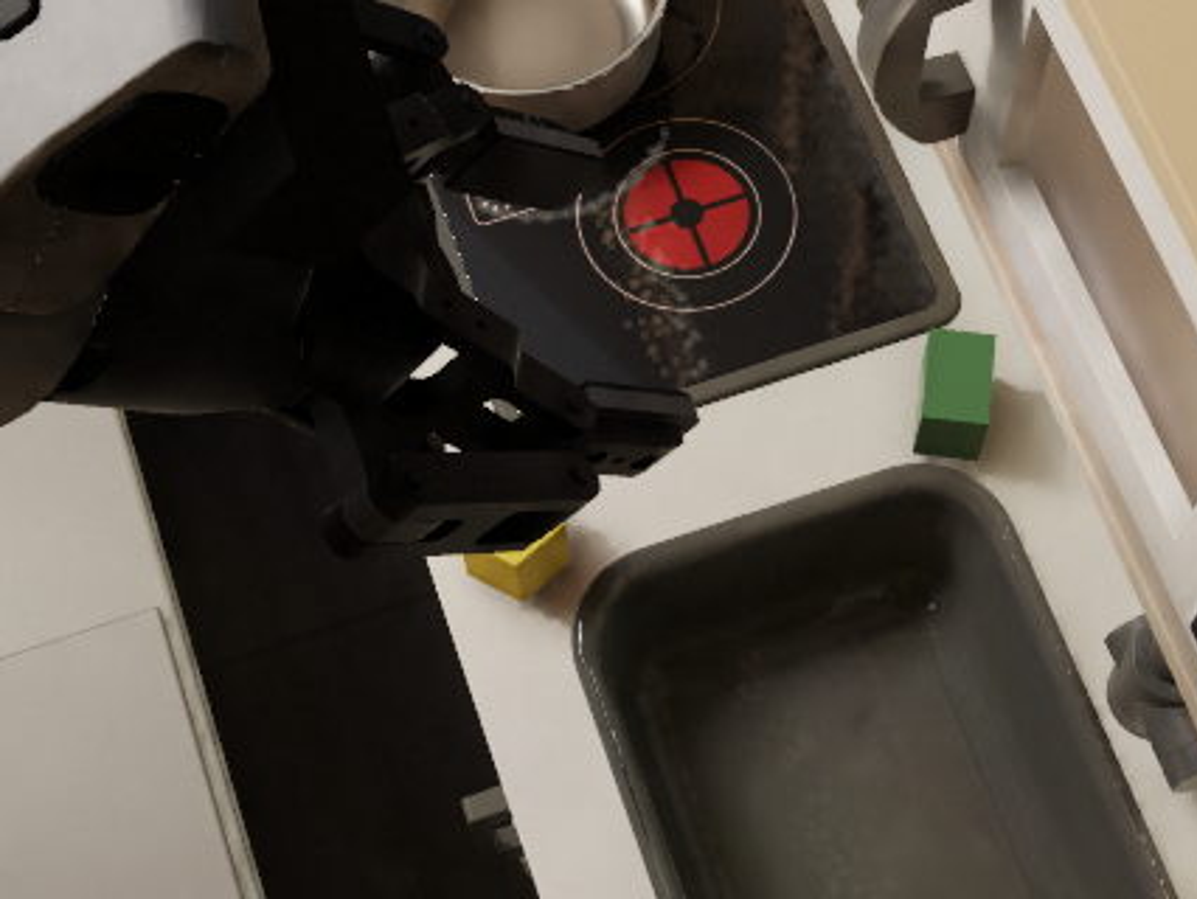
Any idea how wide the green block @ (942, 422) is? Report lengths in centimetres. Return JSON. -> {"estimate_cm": 2.8}
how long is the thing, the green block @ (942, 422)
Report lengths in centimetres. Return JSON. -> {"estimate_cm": 5.1}
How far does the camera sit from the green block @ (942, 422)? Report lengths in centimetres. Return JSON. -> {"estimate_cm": 87.9}
